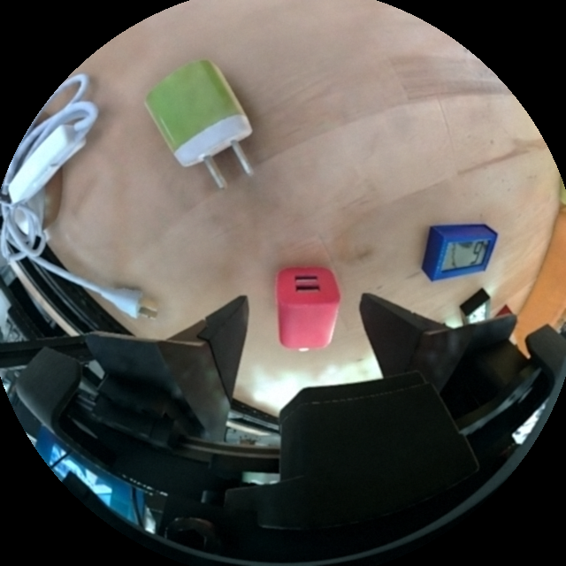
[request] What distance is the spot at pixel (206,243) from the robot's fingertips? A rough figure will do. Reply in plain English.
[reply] About 7 cm.
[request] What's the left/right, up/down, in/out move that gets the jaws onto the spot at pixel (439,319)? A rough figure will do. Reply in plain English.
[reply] 14 cm right, 4 cm down and 4 cm forward, relative to the hand.
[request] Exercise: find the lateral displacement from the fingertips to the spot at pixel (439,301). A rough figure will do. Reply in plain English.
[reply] 12 cm right, more or less.
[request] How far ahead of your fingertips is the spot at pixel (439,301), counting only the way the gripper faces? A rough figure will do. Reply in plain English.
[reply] Around 3 cm to go.
